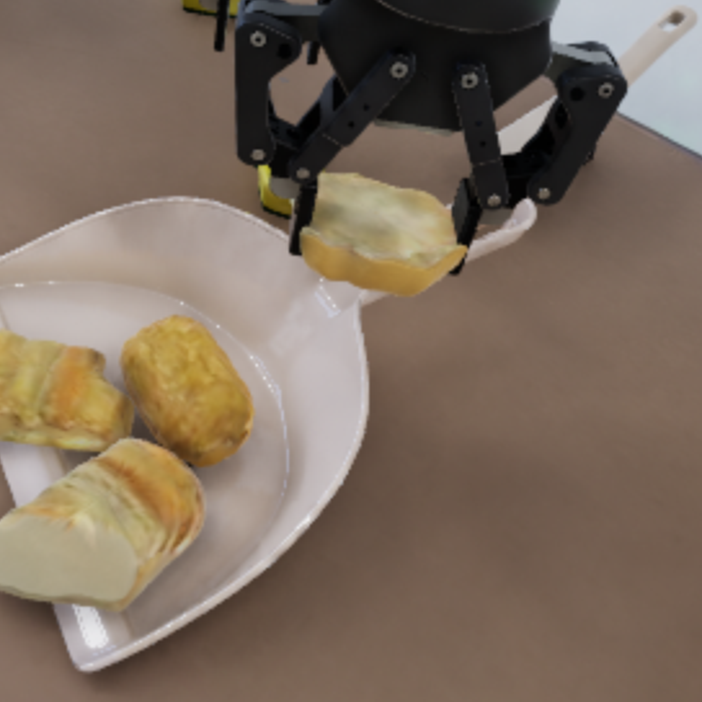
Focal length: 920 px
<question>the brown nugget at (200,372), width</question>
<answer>Close to 5.0 cm.</answer>
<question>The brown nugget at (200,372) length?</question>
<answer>It comes to about 7.6 cm.</answer>
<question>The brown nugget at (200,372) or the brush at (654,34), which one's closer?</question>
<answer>Pretty sure it's the brown nugget.</answer>
